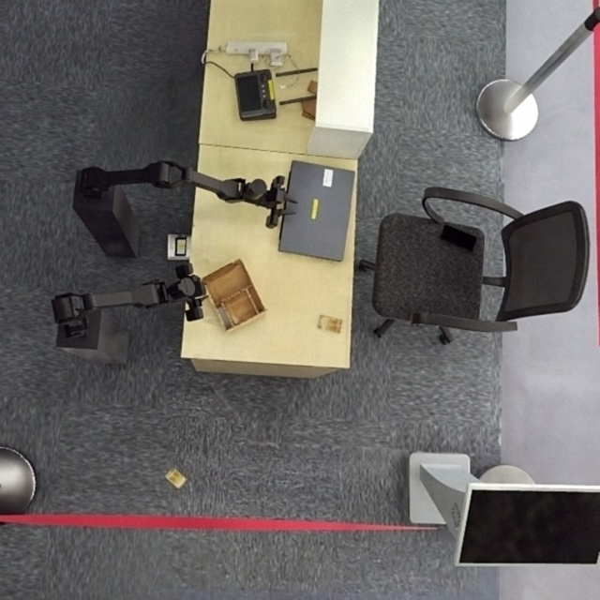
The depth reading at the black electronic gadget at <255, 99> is 2.46 m.
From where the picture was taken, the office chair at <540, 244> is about 2.53 m away.
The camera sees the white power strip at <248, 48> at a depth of 2.50 m.
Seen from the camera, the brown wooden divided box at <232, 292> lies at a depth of 2.33 m.
